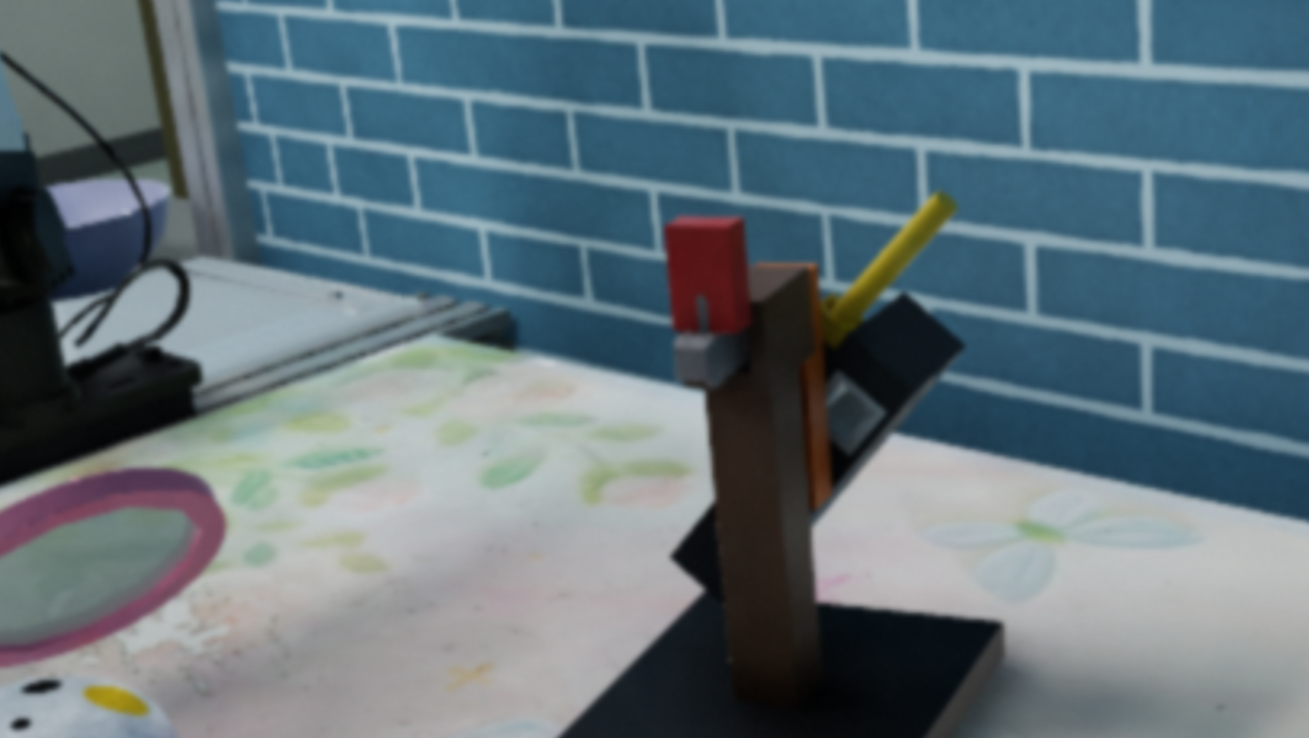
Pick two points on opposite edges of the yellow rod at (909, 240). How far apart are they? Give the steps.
Real size ~ 5.8 cm
Edges: (838, 320), (949, 197)
Size in pixels = sqrt((949 - 838)**2 + (320 - 197)**2) = 166 px
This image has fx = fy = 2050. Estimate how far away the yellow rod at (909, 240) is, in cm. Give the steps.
Distance = focal length * real size / size in pixels = 2050 * 5.8 / 166 = 71.6 cm
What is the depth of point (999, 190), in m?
0.969
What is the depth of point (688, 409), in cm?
104.5
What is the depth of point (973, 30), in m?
0.950
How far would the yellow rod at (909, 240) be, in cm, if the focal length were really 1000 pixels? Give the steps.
Distance = focal length * real size / size in pixels = 1000 * 5.8 / 166 = 34.9 cm
